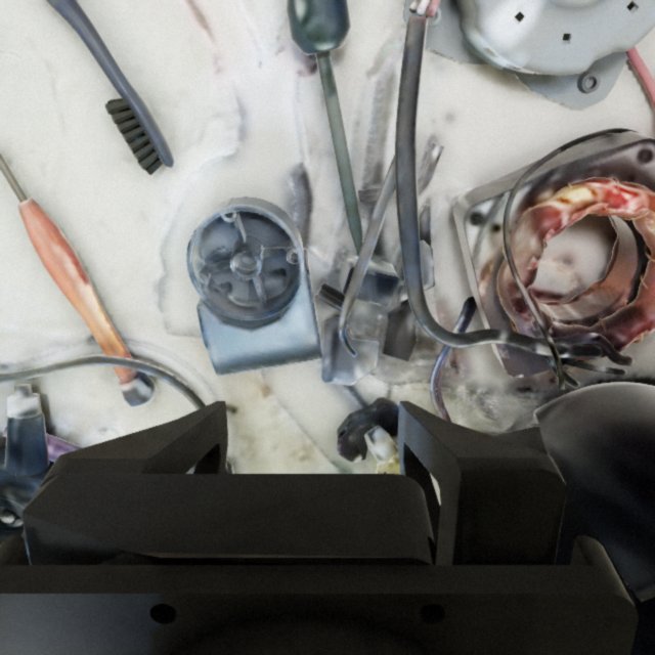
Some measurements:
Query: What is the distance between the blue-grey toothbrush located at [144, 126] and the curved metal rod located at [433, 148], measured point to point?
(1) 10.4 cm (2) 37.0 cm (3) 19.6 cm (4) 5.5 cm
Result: (1)
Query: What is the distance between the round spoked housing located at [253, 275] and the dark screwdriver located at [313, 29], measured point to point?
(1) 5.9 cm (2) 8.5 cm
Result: (2)
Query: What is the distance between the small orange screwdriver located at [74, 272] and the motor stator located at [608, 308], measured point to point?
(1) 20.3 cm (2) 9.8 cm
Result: (1)
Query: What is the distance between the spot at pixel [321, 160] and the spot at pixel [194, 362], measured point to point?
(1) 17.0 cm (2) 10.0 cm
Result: (2)
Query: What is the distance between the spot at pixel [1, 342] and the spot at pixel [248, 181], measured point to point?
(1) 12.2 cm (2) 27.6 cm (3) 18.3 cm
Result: (1)
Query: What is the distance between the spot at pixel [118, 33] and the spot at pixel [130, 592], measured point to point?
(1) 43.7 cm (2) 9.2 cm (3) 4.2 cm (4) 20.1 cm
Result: (4)
